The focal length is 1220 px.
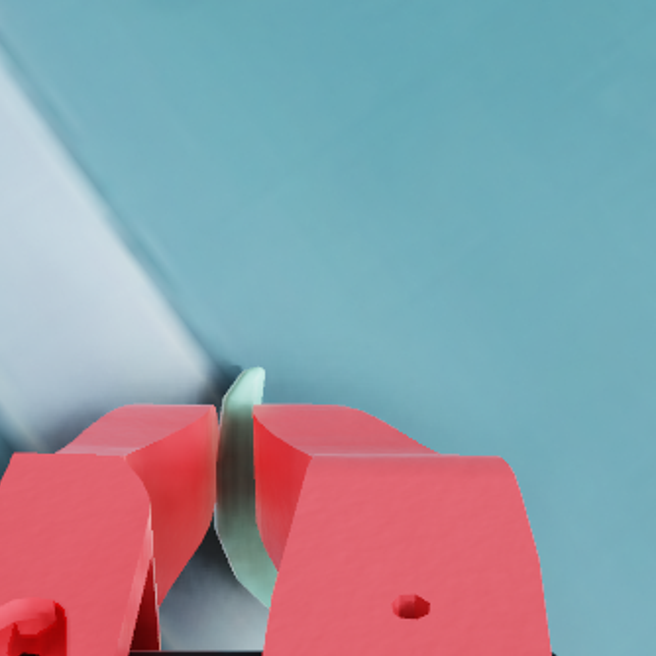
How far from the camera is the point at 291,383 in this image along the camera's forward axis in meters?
0.13

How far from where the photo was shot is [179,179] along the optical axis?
128mm

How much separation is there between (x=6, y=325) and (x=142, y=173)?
0.068 ft

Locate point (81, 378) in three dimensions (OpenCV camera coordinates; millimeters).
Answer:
(-25, 5, 124)

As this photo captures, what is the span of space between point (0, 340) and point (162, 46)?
0.04 meters

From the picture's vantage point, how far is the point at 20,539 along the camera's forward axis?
0.08 meters

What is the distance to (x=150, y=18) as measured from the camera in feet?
0.42

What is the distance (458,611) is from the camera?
0.07m

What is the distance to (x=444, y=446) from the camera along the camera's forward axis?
0.432 ft

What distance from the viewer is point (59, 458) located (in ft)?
0.29

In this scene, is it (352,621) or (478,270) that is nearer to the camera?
(352,621)

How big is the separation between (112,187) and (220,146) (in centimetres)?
1.2

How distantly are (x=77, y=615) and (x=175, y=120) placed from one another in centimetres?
6.7

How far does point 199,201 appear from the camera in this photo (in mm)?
128

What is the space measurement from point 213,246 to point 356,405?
23 millimetres

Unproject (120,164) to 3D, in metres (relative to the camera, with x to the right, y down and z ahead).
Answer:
(-0.022, -0.017, 0.127)

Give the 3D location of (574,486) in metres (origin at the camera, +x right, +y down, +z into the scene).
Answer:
(0.027, 0.017, 0.135)

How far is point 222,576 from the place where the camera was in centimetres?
12.6

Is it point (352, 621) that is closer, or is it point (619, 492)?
point (352, 621)

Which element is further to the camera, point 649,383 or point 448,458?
point 649,383
